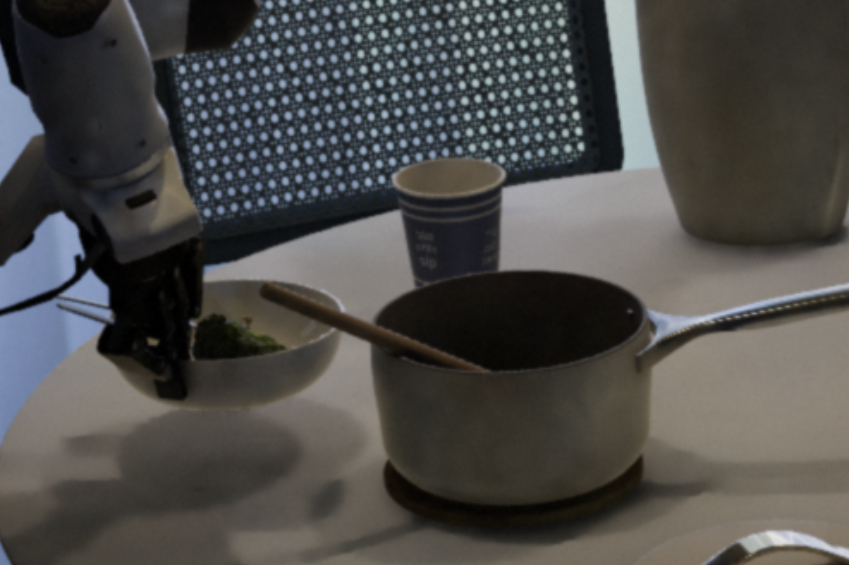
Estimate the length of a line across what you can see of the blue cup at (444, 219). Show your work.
Actual span ~ 7.8 cm
Endpoints: (404, 228), (501, 207)
Apparent span = sqrt((501 - 404)**2 + (228 - 207)**2) = 99 px
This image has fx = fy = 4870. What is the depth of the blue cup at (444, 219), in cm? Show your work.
Depth = focal length * actual span / apparent span = 4870 * 7.8 / 99 = 383.7 cm
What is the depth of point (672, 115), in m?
3.910
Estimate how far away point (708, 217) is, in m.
3.931
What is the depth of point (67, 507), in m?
3.518
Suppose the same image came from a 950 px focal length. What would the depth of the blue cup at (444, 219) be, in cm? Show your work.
Depth = focal length * actual span / apparent span = 950 * 7.8 / 99 = 74.8 cm
